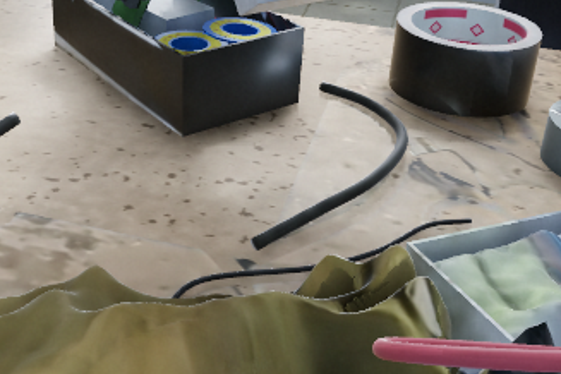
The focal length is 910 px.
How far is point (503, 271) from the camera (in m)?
0.367
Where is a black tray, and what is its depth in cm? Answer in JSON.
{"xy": [246, 93], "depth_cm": 58.7}
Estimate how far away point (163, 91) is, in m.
0.573
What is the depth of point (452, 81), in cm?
60.2
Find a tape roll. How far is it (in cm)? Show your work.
Location: (452, 48)
Edge pixels: (393, 47), (535, 71)
Size in the image = √((535 − 393)² + (71 − 47)²) = 144 px
True size ≈ 9.6 cm
Distance = focal length × true size / size in the image = 910 × 9.6 / 144 = 60.7 cm
